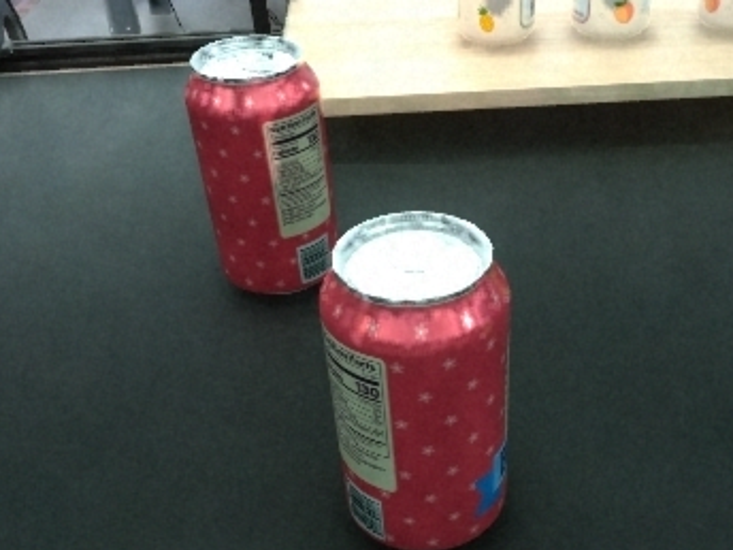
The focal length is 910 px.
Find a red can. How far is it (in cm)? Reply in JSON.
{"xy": [286, 165], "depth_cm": 44.5}
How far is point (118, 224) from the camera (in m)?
0.560
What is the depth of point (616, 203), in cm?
56.9
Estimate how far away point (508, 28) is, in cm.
64.2
